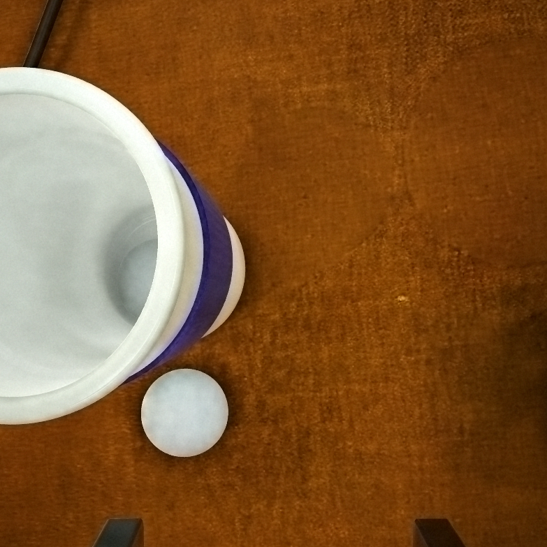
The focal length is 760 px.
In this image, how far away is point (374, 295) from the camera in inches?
13.23

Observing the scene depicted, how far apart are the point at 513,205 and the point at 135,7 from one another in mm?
197

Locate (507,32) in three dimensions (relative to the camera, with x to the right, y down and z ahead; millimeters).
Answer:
(102, -105, 332)

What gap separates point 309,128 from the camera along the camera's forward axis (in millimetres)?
345

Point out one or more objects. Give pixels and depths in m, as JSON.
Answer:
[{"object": "white ball", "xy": [176, 411], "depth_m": 0.310}]

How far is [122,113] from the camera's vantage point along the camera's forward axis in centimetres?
18.8

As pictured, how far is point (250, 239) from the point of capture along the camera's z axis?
0.346 m

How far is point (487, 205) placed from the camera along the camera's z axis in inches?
12.96

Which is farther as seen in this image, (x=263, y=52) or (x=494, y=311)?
(x=263, y=52)

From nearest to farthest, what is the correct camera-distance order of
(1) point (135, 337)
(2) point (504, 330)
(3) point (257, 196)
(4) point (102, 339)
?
(1) point (135, 337)
(4) point (102, 339)
(2) point (504, 330)
(3) point (257, 196)

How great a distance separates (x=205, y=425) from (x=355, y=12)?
19.4 centimetres

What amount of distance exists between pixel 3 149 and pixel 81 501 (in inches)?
7.44

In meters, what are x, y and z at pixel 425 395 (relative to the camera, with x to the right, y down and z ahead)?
(0.066, 0.052, 0.331)

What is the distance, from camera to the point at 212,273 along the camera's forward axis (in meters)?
0.234

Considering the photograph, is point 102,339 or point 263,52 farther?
point 263,52

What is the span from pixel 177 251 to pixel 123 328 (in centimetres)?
14.8

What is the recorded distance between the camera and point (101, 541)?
14.3cm

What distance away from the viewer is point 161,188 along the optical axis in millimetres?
186
